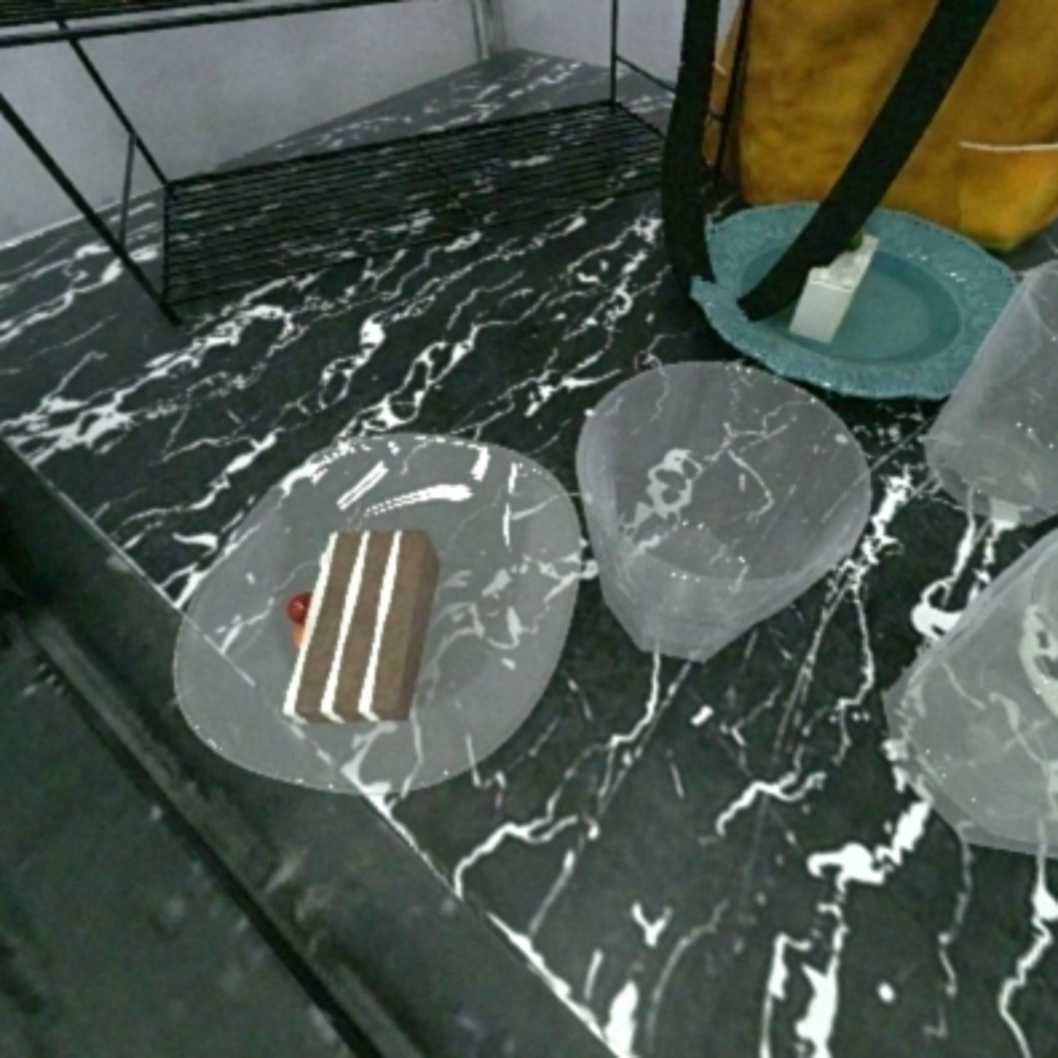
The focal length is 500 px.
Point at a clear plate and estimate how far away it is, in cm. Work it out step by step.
Pixel: (234, 670)
Edges: (333, 792), (423, 434)
Size in the image = sqrt((423 - 333)^2 + (792 - 434)^2) = 369 px
Physical size: about 15.0 cm
Distance from the camera = focal length * physical size / size in the image = 500 * 15.0 / 369 = 20.3 cm
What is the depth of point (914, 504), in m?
0.243
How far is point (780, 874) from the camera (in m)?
0.161
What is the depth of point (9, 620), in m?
0.211
